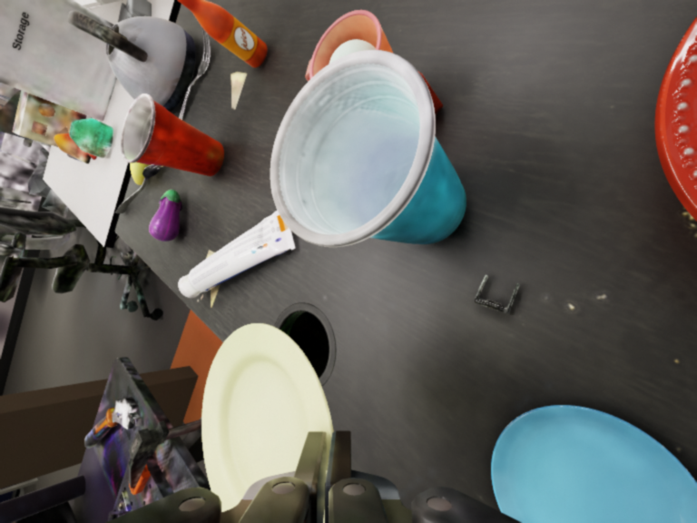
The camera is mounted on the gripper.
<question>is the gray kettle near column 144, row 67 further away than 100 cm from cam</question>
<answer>No</answer>
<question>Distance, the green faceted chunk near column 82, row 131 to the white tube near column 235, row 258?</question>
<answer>About 82.4 cm</answer>
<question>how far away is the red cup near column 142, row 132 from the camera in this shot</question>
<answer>About 40.9 cm</answer>
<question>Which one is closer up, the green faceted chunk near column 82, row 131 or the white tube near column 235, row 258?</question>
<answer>The white tube</answer>
